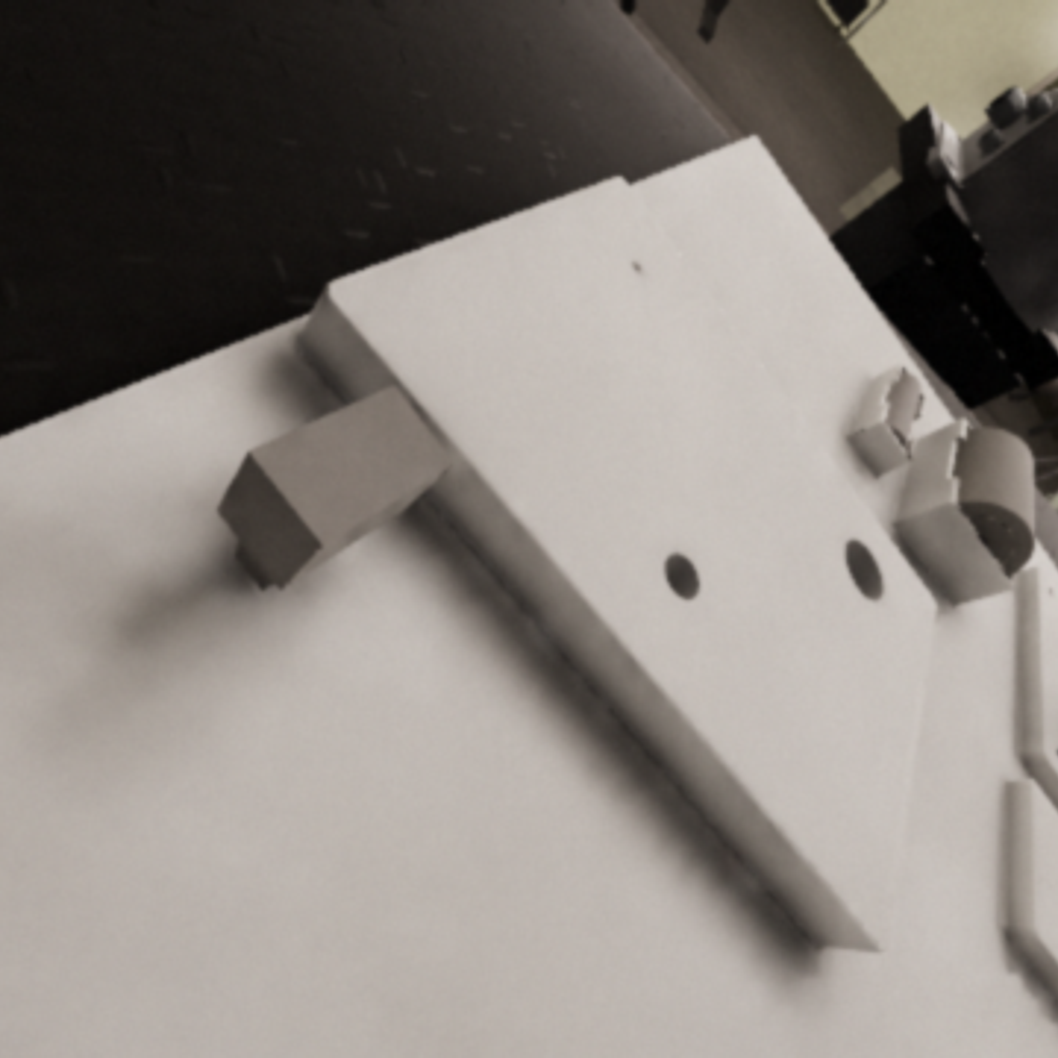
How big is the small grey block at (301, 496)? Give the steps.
Physical size ≈ 2.6 cm
Edge pixels: (238, 538), (420, 420)
Size in pixels = sqrt((420 - 238)^2 + (538 - 420)^2) = 217 px
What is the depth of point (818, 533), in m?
0.159
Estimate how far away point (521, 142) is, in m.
0.181
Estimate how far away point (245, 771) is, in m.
0.078
